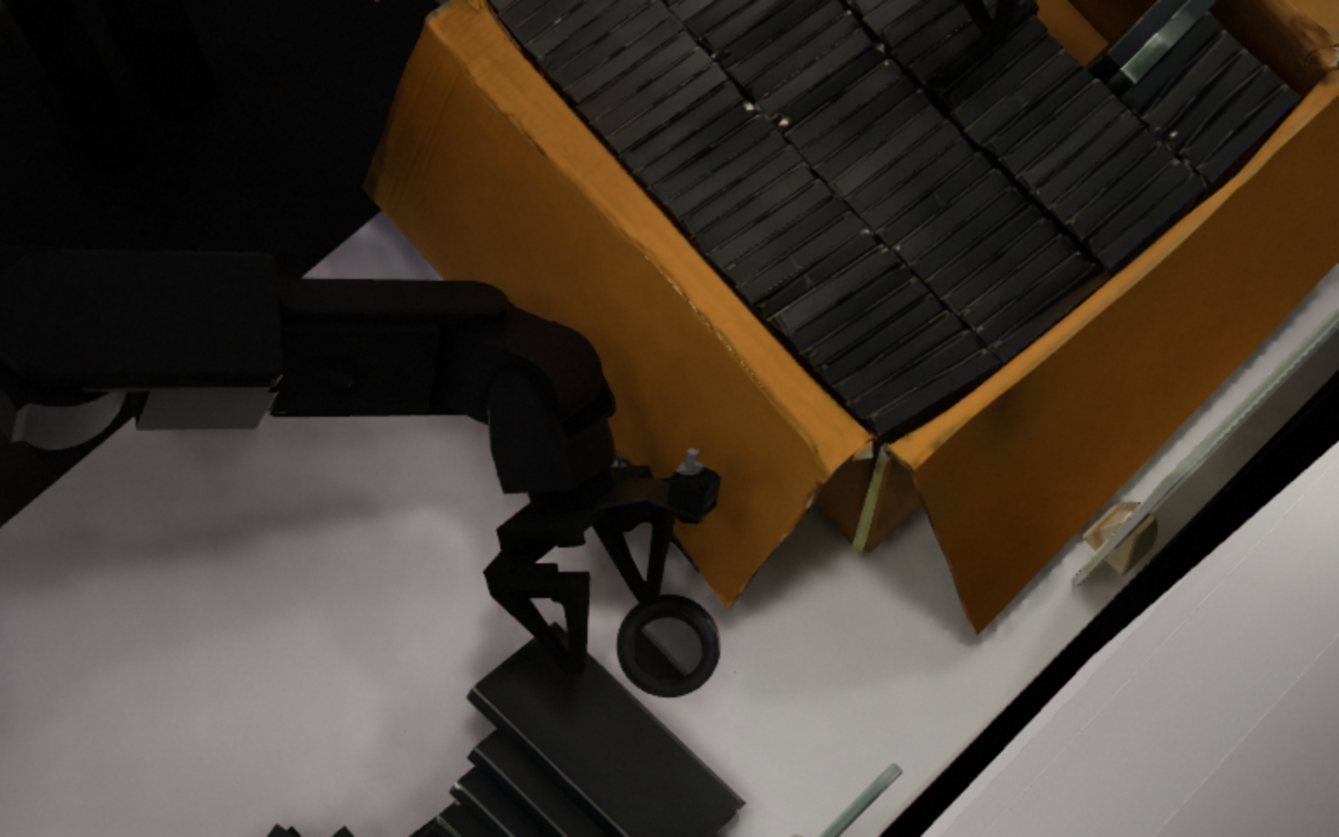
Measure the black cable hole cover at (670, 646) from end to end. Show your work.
Real size ≈ 7.3 cm
Edge pixels: (617, 646), (720, 646)
Size in the image = 720 − 617 = 103 px
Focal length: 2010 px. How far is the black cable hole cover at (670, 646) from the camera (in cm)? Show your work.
Distance = focal length × real size ÷ size in the image = 2010 × 7.3 ÷ 103 = 142.5 cm
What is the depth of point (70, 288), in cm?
115.7
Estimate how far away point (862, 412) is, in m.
1.270
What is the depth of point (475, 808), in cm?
132.3
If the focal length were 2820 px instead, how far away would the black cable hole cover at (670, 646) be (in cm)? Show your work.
Distance = focal length × real size ÷ size in the image = 2820 × 7.3 ÷ 103 = 199.9 cm
